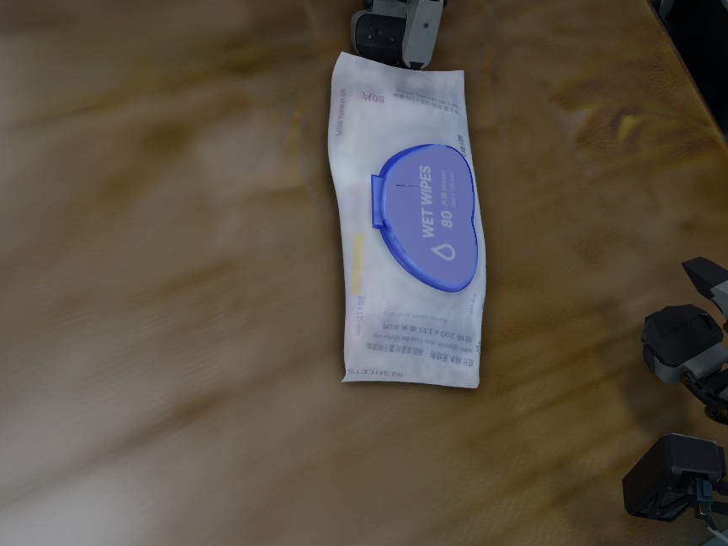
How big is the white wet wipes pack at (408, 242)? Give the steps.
Real span ≈ 23.6 cm
Opposite edges: (399, 68), (416, 382)
Apparent span = √((416 - 399)² + (382 - 68)²) = 314 px
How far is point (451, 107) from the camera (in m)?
0.699
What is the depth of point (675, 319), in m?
0.665
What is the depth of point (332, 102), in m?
0.674
